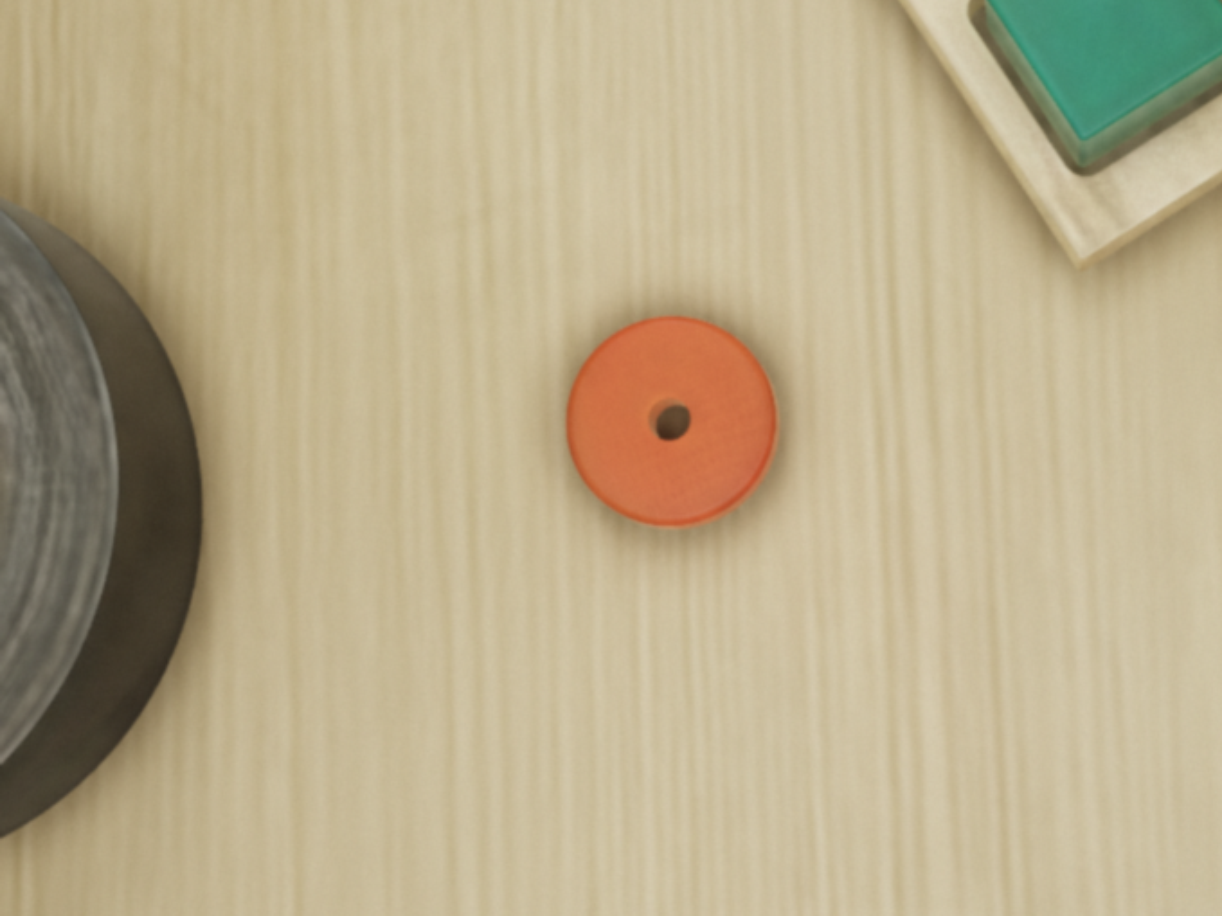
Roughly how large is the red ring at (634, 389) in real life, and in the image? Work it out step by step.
Real size ≈ 3.8 cm
Edge pixels: (565, 422), (779, 422)
Size in the image = 779 - 565 = 214 px
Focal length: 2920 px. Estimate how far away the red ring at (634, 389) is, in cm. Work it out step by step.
Depth = focal length * real size / size in the image = 2920 * 3.8 / 214 = 51.9 cm
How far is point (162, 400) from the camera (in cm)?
51.1
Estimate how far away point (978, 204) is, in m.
0.527
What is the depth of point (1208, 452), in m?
0.518
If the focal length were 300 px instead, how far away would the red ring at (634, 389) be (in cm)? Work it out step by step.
Depth = focal length * real size / size in the image = 300 * 3.8 / 214 = 5.3 cm
